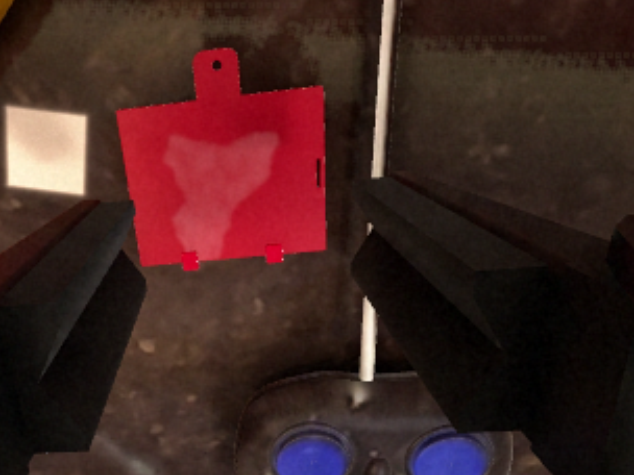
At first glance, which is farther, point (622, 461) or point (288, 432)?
point (288, 432)

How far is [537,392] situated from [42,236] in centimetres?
7.2

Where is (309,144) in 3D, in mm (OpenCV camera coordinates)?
(-4, -26, 143)

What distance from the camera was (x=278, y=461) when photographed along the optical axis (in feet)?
0.489

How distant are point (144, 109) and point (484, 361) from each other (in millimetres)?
108

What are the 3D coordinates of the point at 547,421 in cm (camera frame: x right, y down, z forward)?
(2.4, 2.1, 6.1)

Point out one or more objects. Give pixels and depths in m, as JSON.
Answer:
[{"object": "red battery cover", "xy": [251, 182], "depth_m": 0.143}]

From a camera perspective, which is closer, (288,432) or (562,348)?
(562,348)

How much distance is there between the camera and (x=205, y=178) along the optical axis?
5.51 inches

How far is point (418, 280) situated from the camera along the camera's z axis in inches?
3.38

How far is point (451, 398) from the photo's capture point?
0.066 metres

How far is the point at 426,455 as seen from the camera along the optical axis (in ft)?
0.515

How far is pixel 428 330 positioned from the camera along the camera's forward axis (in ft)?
0.252

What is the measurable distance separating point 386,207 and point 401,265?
0.013 m

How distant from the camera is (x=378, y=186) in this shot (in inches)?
3.96

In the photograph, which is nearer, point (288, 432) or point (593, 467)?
point (593, 467)

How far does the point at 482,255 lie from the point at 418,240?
12 mm

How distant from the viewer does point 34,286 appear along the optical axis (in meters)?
0.054
